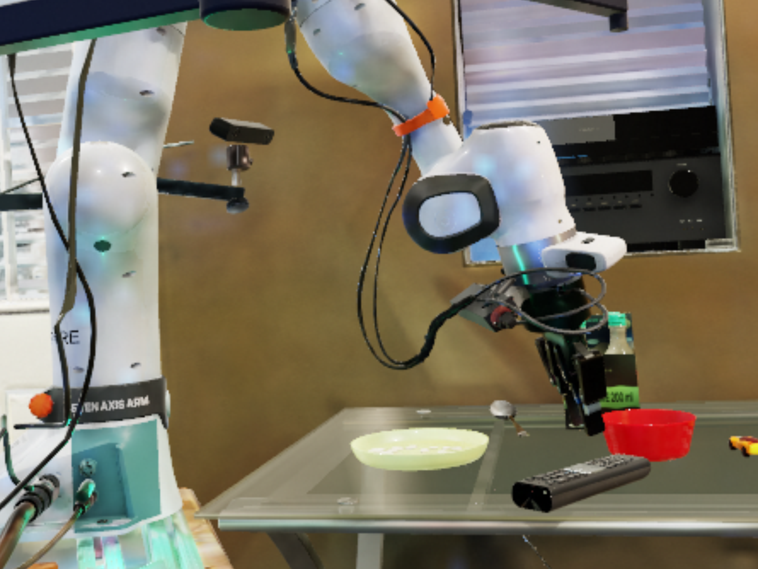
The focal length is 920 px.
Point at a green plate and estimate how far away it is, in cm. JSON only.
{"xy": [431, 436], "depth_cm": 131.6}
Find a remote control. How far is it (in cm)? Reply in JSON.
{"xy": [576, 479], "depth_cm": 96.5}
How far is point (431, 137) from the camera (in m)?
1.11
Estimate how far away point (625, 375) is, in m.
1.35
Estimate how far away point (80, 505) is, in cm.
86.8
